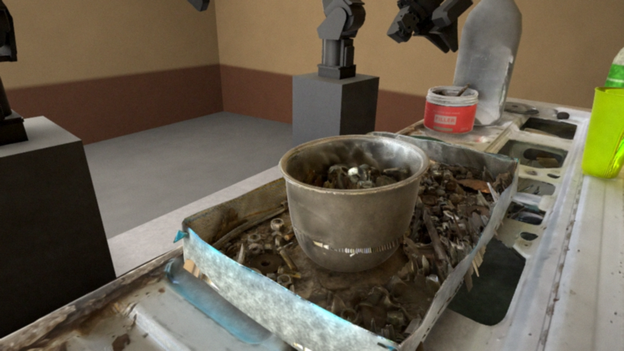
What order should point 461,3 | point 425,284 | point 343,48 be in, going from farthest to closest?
point 343,48 → point 461,3 → point 425,284

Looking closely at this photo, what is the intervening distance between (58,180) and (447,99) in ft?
2.196

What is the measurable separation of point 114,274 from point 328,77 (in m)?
0.559

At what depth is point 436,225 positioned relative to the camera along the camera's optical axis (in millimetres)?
414

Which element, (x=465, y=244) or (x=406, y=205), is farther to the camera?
(x=465, y=244)

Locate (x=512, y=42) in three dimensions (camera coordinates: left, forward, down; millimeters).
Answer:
(-412, 757, -274)

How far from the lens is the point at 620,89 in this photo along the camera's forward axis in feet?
1.860

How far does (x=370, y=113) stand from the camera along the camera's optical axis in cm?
85.3

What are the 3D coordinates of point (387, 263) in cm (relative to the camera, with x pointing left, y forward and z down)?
(-7.6, 37.0, 8.9)

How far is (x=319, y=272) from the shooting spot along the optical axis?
1.169ft

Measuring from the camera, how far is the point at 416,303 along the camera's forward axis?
31.3 cm

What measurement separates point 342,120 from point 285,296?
548 millimetres

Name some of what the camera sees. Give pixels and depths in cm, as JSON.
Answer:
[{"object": "red jar", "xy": [446, 109], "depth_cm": 75.1}, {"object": "round container", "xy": [314, 211], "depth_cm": 30.6}]

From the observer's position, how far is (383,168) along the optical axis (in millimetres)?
396

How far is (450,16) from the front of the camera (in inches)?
24.95

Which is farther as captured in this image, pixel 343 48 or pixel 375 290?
pixel 343 48

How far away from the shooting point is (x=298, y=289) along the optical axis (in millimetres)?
337
